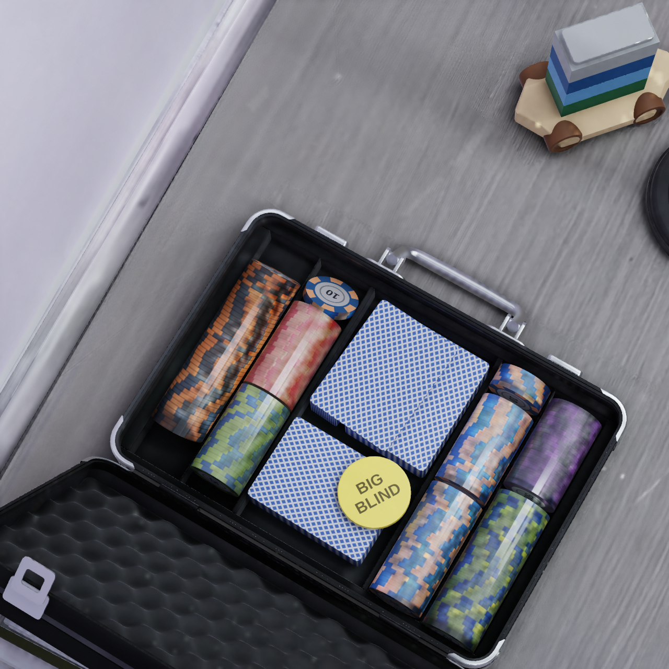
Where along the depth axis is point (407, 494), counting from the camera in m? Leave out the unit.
1.23

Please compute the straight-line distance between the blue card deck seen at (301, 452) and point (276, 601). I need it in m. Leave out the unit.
0.11

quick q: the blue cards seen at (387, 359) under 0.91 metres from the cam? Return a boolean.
False

